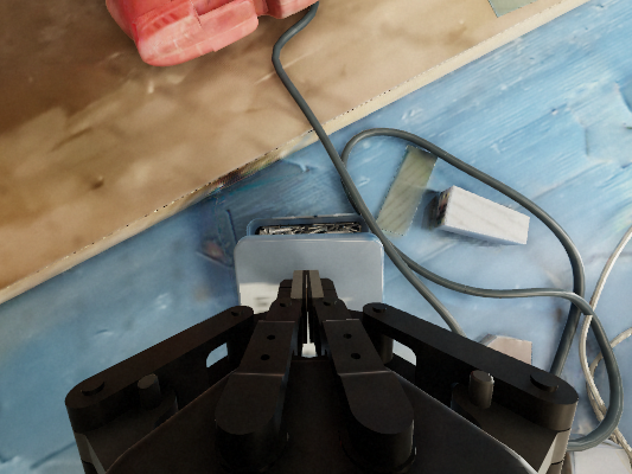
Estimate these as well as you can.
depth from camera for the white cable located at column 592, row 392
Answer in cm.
21.5
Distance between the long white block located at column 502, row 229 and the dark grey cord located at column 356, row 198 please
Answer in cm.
10.9
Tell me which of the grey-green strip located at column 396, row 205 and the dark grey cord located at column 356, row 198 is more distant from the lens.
grey-green strip
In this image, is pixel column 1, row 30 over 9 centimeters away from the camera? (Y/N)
Y
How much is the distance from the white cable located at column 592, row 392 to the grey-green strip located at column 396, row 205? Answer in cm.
18.7
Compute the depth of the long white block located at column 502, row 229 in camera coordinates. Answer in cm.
21.6
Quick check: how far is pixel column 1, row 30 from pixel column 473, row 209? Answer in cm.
41.3
